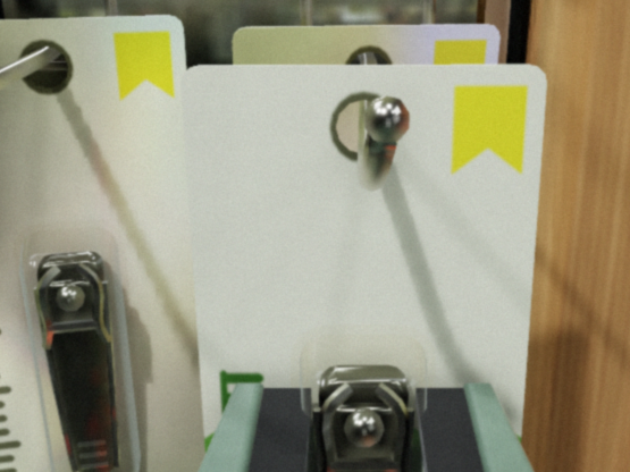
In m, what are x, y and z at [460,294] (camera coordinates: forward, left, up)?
(0.134, -0.023, -0.009)

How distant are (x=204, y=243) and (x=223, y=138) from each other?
0.017 meters

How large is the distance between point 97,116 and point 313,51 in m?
0.045

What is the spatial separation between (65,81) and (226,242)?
0.191 ft

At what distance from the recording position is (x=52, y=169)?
6.88 inches

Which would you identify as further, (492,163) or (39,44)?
(39,44)

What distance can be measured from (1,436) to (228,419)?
0.092m

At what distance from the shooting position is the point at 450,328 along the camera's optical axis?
0.136 meters

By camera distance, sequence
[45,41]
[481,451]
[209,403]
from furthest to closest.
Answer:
[45,41]
[209,403]
[481,451]

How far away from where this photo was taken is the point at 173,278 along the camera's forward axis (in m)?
0.189

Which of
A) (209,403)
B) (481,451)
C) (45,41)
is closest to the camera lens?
(481,451)

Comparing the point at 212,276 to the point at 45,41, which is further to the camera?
the point at 45,41

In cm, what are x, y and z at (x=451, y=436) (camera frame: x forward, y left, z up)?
(12.3, -1.9, -2.9)

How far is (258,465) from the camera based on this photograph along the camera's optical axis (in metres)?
0.117

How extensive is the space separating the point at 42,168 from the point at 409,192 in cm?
8.2

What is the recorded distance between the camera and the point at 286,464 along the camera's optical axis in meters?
0.117

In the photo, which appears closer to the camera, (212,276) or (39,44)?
(212,276)

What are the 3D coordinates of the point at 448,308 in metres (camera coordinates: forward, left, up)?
(0.135, -0.021, -0.011)

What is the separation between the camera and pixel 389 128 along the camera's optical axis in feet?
0.265

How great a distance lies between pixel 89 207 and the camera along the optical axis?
0.588 ft

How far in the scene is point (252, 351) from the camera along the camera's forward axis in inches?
5.46

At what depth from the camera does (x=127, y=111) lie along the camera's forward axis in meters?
0.173
